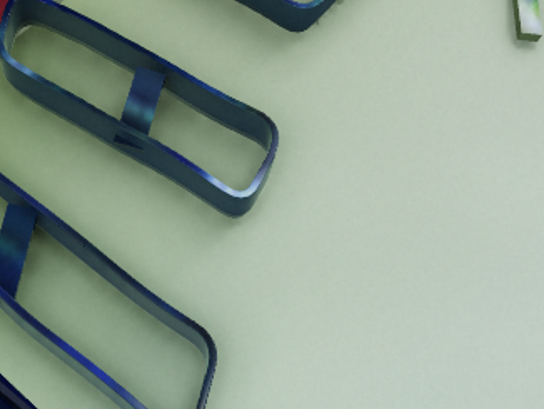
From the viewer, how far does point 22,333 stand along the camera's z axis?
1.597 ft

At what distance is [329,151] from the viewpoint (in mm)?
564

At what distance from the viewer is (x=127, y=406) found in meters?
0.456

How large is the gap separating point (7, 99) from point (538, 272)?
1.091 ft

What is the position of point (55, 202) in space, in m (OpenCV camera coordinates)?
(-0.121, 0.000, 0.522)

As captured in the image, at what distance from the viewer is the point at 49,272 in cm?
50.3

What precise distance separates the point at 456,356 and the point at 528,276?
0.072 metres

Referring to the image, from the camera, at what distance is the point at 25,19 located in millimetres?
559

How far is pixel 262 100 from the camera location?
1.878 feet

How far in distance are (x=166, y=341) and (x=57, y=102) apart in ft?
0.489

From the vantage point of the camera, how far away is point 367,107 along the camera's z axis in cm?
58.2

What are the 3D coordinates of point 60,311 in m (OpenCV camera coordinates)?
(-0.113, 0.058, 0.495)

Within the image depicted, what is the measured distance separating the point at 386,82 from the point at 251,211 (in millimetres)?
131

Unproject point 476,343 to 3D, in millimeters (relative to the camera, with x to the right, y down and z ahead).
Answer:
(119, 81, 522)

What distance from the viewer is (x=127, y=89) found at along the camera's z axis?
0.561m

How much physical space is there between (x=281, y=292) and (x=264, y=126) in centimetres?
9.7

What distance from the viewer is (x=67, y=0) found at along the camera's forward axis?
0.583 metres
